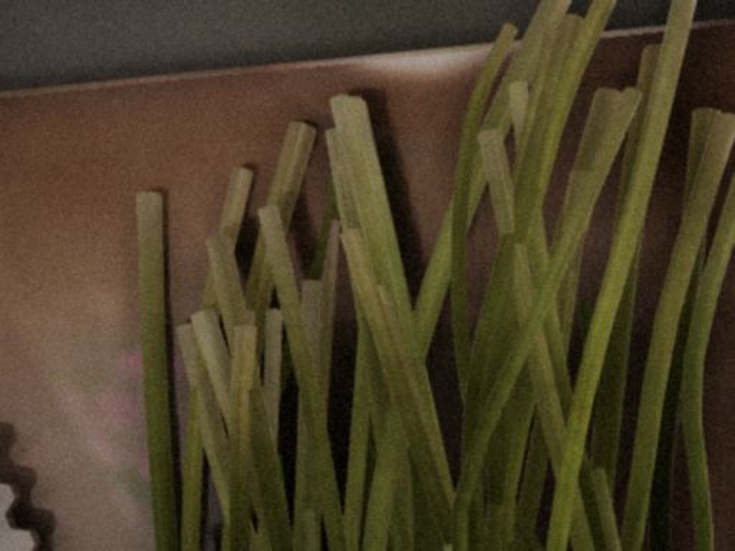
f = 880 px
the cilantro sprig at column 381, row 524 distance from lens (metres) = 0.115
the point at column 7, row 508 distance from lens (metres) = 0.122
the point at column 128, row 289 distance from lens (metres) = 0.131
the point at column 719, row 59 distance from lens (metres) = 0.135
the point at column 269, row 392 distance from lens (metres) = 0.125
